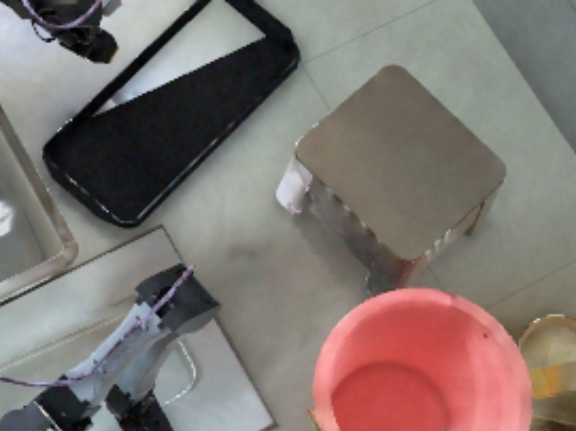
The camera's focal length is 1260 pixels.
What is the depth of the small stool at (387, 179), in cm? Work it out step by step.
Actual size ≈ 31.8 cm
Opposite edges: (323, 117), (451, 241)
Size in the image = √((451 - 323)² + (241 - 117)²) = 178 px
Depth = focal length · actual size / size in the image = 1260 · 31.8 / 178 = 225.1 cm
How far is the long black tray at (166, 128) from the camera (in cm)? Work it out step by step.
Actual size ≈ 54.6 cm
Opposite edges: (76, 200), (266, 10)
Size in the image = √((266 - 76)² + (200 - 10)²) = 269 px
Depth = focal length · actual size / size in the image = 1260 · 54.6 / 269 = 255.7 cm
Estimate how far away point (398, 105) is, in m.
2.230
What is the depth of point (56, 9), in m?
2.152
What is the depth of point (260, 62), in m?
2.477
